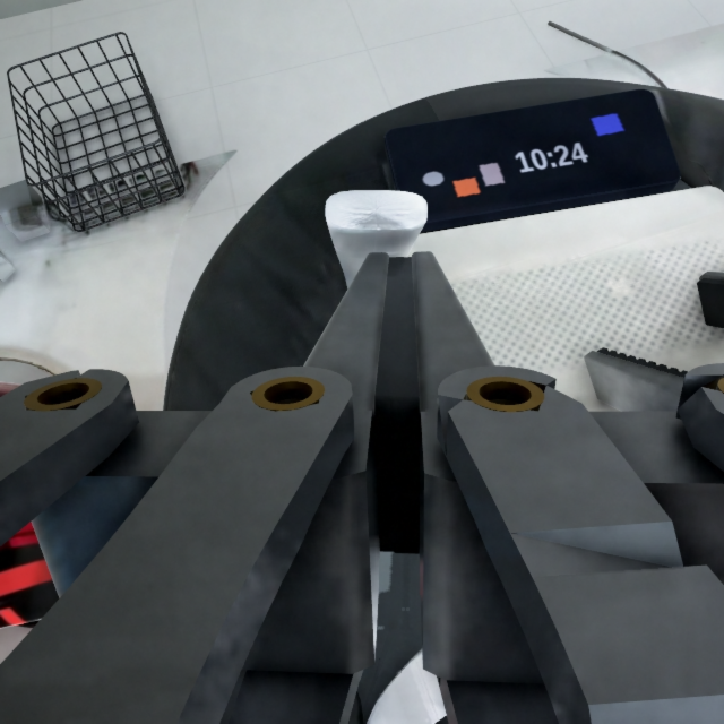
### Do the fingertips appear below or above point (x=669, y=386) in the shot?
The fingertips appear above point (x=669, y=386) in the shot.

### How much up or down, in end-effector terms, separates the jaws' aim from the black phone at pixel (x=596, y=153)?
Target offset 0.019 meters up.

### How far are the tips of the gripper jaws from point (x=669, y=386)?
About 0.103 meters straight-line.

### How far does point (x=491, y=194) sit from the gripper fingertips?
It measures 0.190 meters.

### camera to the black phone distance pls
It's roughly 0.285 meters from the lens.

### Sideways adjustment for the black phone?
It's 0.102 meters to the right.

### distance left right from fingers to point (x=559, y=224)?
Looks like 0.072 meters to the right.

